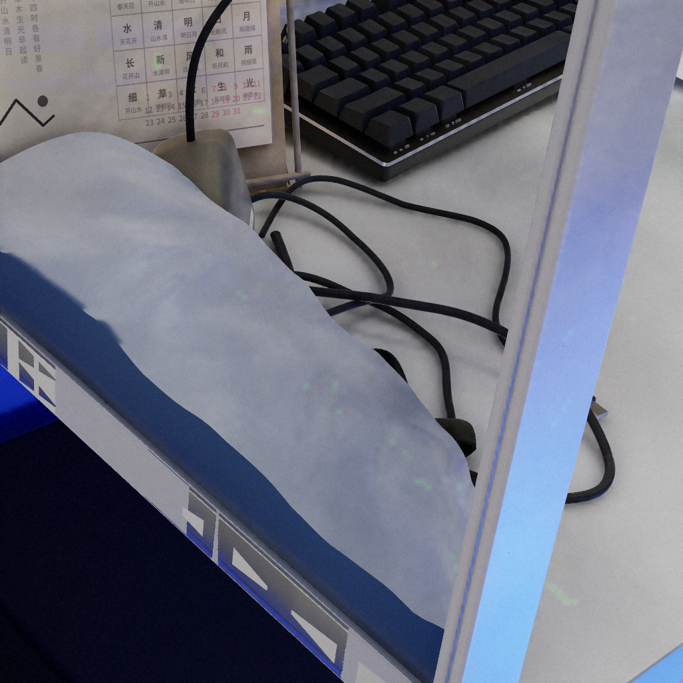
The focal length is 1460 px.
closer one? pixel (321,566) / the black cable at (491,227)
pixel (321,566)
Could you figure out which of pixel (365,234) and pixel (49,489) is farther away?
pixel (49,489)
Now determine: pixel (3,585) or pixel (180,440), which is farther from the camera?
pixel (3,585)
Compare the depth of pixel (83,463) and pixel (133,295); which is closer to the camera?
pixel (133,295)
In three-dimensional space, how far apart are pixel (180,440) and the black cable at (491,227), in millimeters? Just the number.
258
